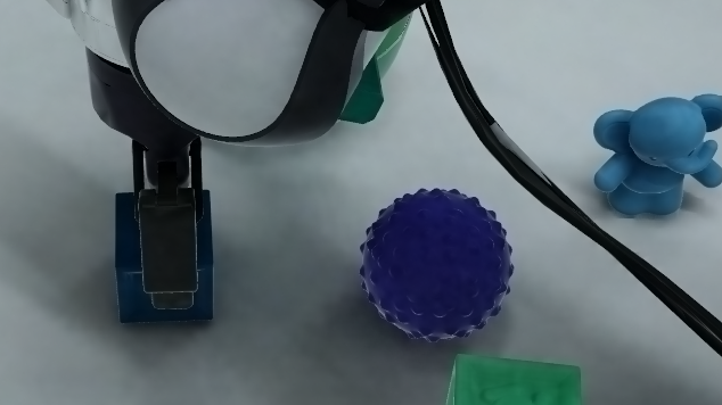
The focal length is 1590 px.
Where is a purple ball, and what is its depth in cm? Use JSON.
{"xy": [444, 274], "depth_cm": 83.7}
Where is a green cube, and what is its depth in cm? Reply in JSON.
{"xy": [494, 402], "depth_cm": 68.5}
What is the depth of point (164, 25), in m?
0.570
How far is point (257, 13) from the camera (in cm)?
55.1
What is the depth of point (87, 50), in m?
0.758
